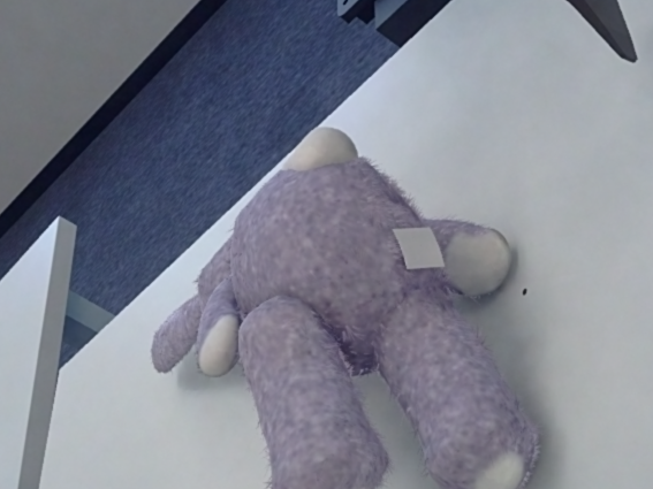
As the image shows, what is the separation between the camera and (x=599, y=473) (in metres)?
0.582

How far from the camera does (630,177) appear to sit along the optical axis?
669 millimetres

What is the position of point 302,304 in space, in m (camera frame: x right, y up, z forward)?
(-0.012, -0.029, 0.622)

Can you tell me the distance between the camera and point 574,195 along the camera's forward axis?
69.9 cm

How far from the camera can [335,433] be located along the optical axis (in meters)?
0.571

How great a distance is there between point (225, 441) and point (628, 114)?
0.356 m

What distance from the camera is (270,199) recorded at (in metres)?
0.644

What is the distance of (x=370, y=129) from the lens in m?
0.928

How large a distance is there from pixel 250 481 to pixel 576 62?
0.332m

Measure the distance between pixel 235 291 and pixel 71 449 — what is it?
45.1 centimetres

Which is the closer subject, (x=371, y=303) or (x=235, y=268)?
(x=371, y=303)

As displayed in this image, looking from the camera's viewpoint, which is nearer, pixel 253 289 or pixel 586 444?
pixel 586 444

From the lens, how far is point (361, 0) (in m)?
1.021

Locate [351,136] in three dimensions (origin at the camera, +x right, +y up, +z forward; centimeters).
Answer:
(1.9, 8.0, 94.6)

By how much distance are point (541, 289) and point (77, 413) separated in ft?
1.802

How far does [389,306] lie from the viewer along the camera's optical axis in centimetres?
62.6

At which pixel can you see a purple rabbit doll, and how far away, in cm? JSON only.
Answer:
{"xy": [279, 285], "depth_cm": 62.9}

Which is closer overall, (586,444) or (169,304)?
(586,444)
